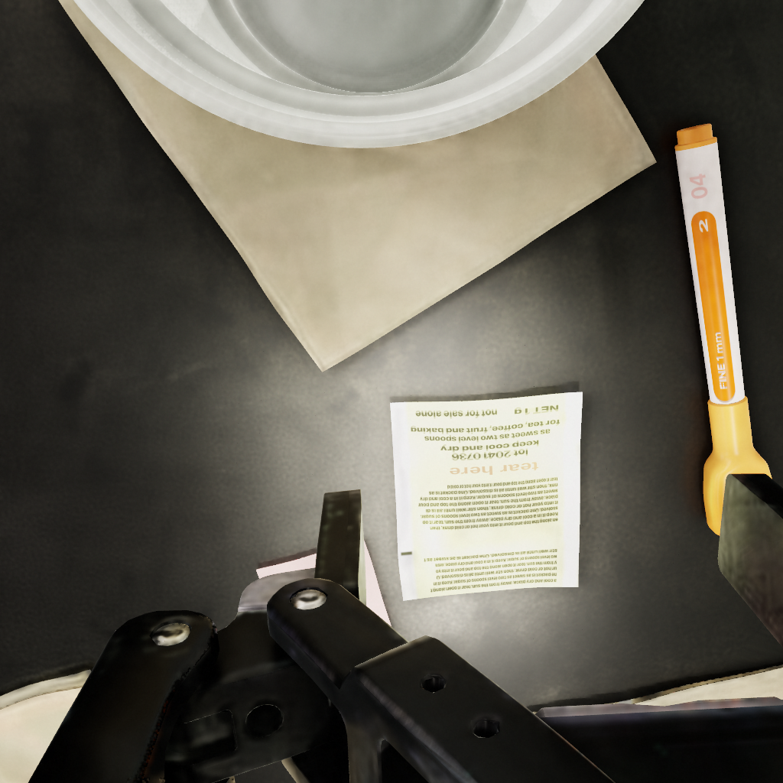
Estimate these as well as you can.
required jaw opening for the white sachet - 6 centimetres
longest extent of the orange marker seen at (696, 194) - 8 centimetres
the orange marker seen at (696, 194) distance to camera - 21 centimetres
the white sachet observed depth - 24 centimetres
